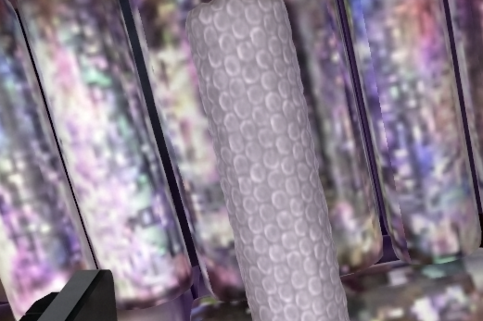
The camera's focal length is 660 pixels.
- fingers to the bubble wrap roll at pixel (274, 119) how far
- 0.263 m.
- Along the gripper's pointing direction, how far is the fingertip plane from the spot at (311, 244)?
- 0.258 m.
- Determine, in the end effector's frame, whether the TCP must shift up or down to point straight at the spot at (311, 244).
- Down.
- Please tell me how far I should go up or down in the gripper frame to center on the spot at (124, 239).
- 0.094 m down.
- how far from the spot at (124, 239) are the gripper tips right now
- 0.349 m.
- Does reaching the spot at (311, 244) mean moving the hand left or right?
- Right.
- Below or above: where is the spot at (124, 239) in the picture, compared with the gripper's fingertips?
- Above.
